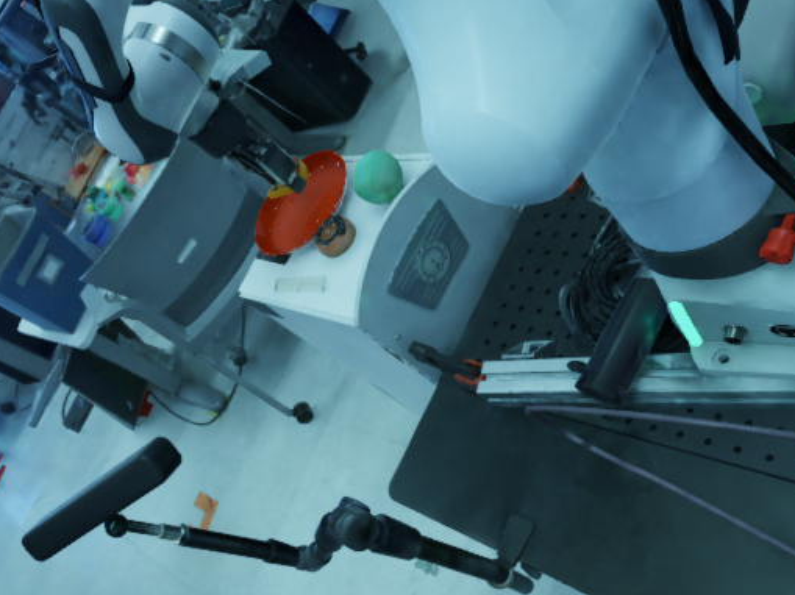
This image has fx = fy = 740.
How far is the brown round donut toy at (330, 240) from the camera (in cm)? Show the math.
True span ≈ 6.2 cm
Endpoints: (318, 252), (351, 220)
Span in pixels = √((351 - 318)² + (252 - 220)²) = 46 px
Distance from the camera = focal length · true span / span in pixels = 740 · 6.2 / 46 = 99.7 cm
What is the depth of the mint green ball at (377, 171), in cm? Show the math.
True span ≈ 6.9 cm
Endpoints: (377, 149), (377, 204)
Span in pixels = 204 - 149 = 55 px
Distance from the camera = focal length · true span / span in pixels = 740 · 6.9 / 55 = 92.8 cm
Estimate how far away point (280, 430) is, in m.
2.26
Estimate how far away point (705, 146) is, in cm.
47.2
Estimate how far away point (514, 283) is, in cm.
90.5
